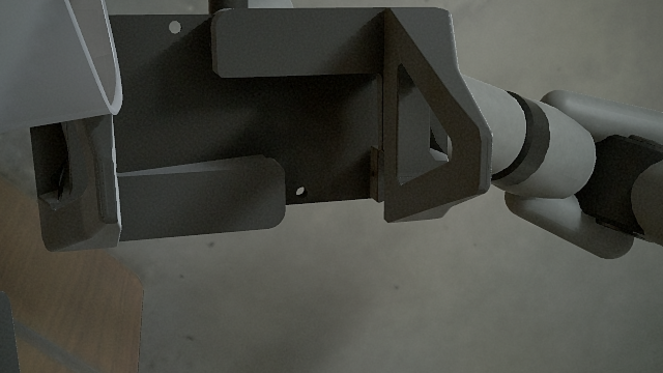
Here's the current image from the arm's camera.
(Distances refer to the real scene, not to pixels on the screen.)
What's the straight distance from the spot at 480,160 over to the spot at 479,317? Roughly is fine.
My estimate is 78cm.

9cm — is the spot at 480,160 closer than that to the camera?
nope

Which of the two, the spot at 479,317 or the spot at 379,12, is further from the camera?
My answer is the spot at 479,317.

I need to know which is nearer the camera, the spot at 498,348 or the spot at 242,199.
The spot at 242,199.

